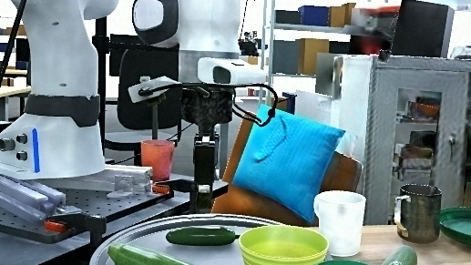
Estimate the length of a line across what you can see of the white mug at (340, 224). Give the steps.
Actual size: about 10.6 cm
Opposite edges: (340, 191), (340, 256)
Size in the image = 256 - 191 = 65 px
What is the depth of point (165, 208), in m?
0.910
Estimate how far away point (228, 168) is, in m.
2.511
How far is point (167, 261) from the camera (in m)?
0.576
